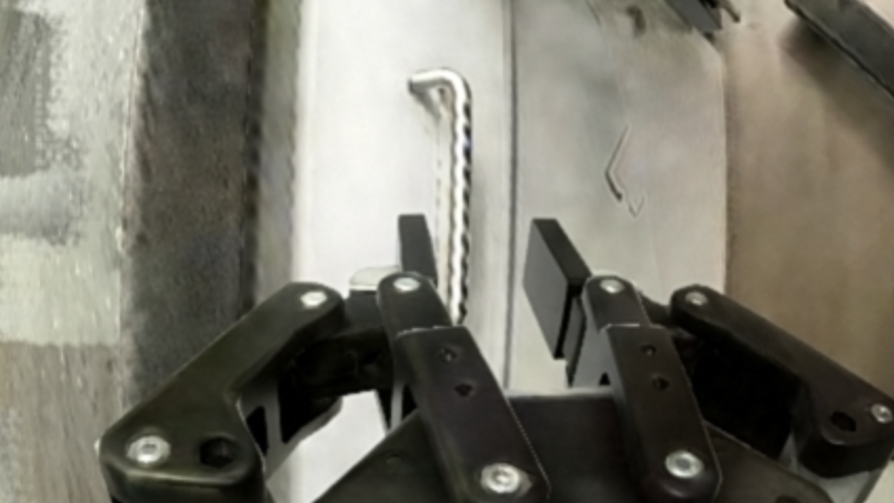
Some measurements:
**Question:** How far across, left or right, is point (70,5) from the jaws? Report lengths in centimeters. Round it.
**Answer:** 13 cm left

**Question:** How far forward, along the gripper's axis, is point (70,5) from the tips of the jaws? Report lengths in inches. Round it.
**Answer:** 2 in

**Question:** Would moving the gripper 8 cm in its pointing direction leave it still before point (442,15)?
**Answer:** yes

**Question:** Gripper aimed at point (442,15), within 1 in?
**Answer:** no

